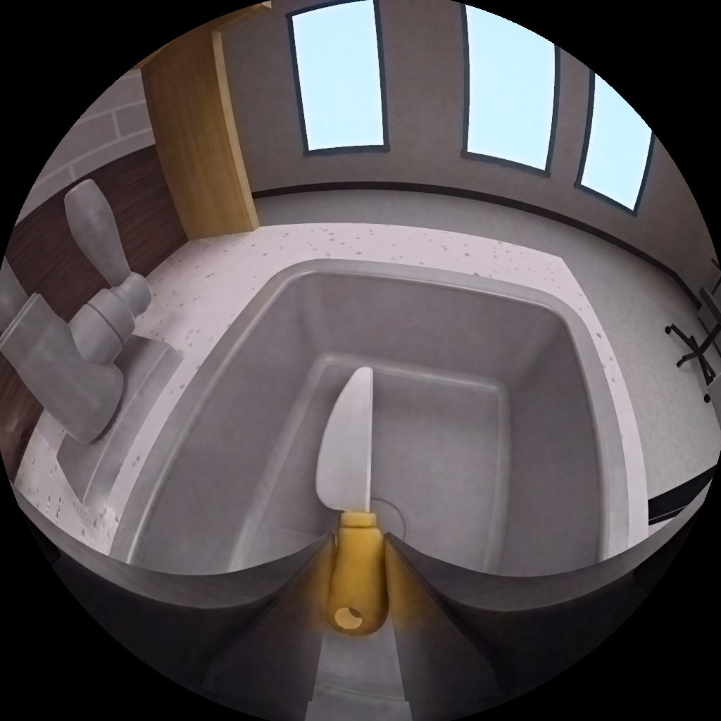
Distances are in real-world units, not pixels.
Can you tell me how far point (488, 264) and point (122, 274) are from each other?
206 millimetres

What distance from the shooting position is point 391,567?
0.208 feet

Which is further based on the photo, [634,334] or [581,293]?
[634,334]

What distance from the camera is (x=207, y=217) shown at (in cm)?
20.3

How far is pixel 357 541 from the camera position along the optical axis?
8.0 cm

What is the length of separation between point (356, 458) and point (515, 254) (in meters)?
0.175

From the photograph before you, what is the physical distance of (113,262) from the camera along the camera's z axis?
70 mm

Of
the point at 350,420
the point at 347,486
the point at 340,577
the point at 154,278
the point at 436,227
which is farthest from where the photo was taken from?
the point at 436,227

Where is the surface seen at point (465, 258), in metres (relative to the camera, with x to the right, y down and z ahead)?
(0.069, -0.067, 0.150)

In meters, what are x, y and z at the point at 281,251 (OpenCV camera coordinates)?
(-0.058, -0.081, 0.171)

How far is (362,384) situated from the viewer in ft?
0.435

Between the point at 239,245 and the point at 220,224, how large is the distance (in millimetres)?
54

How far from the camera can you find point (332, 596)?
6.6cm

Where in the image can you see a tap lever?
(105, 241)

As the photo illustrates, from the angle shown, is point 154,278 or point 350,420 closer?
point 350,420

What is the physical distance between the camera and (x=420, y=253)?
0.506 ft

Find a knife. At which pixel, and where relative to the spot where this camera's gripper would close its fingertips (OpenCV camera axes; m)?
[348, 457], offset (-0.004, -0.031, 0.021)

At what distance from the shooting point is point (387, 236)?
0.174 m

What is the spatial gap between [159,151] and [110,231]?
20.3 cm
